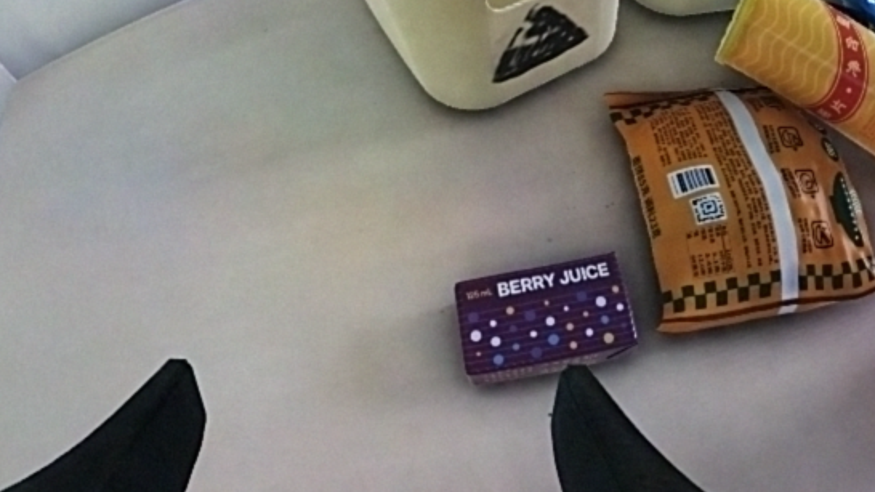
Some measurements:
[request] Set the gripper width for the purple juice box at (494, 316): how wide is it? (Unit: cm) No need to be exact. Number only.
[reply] 5
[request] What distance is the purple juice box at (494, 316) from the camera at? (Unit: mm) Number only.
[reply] 275
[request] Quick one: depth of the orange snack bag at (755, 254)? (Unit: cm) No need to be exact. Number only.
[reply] 25
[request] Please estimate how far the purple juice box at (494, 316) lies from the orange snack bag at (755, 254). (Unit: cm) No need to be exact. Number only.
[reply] 14
